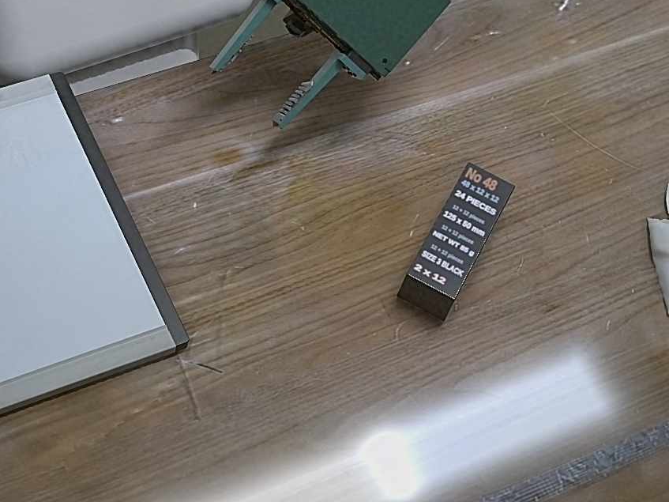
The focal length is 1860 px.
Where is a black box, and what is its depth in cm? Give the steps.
Pixel: (476, 189)
Edge pixels: (419, 308), (491, 173)
Size in the image = √((491 − 419)² + (308 − 173)²) = 153 px
Actual size ≈ 13.5 cm
Depth = focal length × actual size ÷ size in the image = 1860 × 13.5 ÷ 153 = 164.1 cm
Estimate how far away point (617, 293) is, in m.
1.59
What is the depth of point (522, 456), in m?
1.50
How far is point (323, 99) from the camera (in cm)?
166.1
